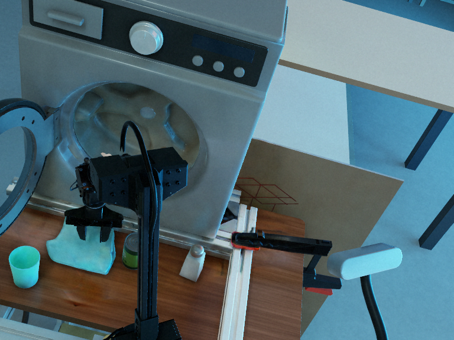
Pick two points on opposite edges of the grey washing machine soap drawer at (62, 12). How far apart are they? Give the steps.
True size ≈ 10.2 cm
Edges: (33, 4), (102, 24)
Size in the image = √((102 - 33)² + (24 - 4)²) = 72 px
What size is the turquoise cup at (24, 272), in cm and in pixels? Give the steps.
True size ≈ 7.7 cm
Edges: (24, 245), (24, 288)
Size in the image = 288 - 245 = 43 px
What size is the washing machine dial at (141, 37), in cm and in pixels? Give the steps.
True size ≈ 4.8 cm
Edges: (129, 37), (163, 37)
Size in the image = 163 - 129 = 34 px
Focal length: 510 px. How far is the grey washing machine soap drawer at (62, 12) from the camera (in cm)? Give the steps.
Distance from the camera = focal length · true size / size in the image = 510 · 10.2 / 72 = 72.2 cm
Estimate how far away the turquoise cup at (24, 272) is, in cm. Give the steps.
Distance from the camera = focal length · true size / size in the image = 510 · 7.7 / 43 = 91.3 cm
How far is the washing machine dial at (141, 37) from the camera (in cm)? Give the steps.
Distance from the camera = focal length · true size / size in the image = 510 · 4.8 / 34 = 72.0 cm
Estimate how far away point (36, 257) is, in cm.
88.6
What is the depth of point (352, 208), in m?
1.17
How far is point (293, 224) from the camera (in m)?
1.15
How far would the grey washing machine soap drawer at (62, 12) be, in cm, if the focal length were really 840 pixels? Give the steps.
Distance from the camera = focal length · true size / size in the image = 840 · 10.2 / 72 = 119.0 cm
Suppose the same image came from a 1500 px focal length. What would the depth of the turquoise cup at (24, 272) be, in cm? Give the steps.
Distance from the camera = focal length · true size / size in the image = 1500 · 7.7 / 43 = 268.6 cm
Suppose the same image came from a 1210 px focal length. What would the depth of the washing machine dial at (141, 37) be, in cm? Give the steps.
Distance from the camera = focal length · true size / size in the image = 1210 · 4.8 / 34 = 170.8 cm
